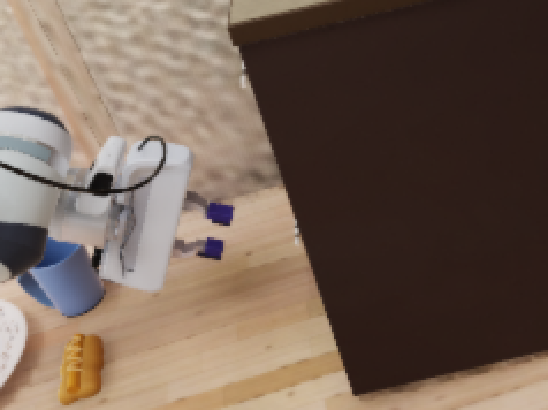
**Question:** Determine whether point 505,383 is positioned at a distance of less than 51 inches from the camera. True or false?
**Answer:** true

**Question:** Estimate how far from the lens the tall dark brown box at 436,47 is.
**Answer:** 22.2 inches

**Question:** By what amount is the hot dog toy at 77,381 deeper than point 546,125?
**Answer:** 13.7 inches

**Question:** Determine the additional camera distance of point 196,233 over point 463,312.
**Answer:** 16.7 inches

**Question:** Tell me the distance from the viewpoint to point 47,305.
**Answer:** 43.4 inches

